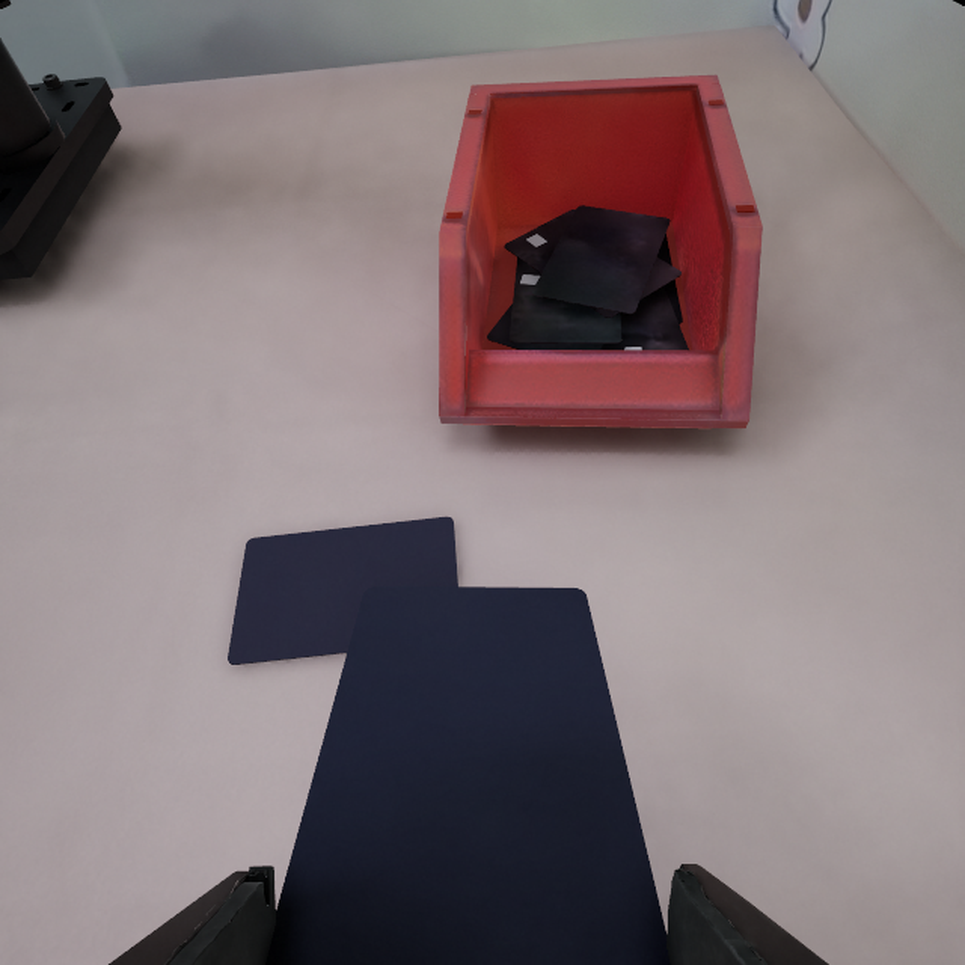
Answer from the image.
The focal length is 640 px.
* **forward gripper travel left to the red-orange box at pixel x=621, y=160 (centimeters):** 30
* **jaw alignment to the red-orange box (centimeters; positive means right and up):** 8, 18
